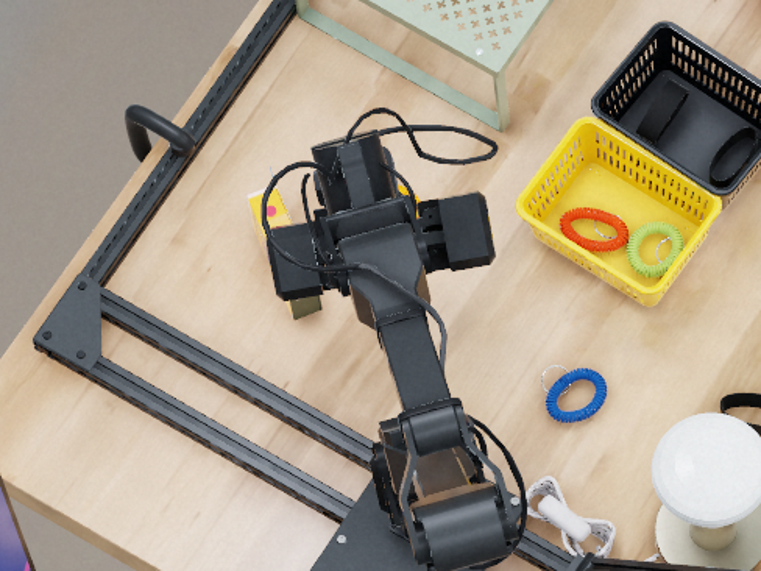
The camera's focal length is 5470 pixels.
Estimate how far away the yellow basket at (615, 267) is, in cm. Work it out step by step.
Physical size ~ 15.5 cm
Edge pixels: (544, 163), (690, 258)
Apparent size = sqrt((690 - 544)**2 + (258 - 163)**2) = 174 px
Distance from the camera = focal length * physical size / apparent size = 5470 * 15.5 / 174 = 487.3 cm
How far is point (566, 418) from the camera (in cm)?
471.3
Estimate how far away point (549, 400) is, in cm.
471.8
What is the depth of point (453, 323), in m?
4.756
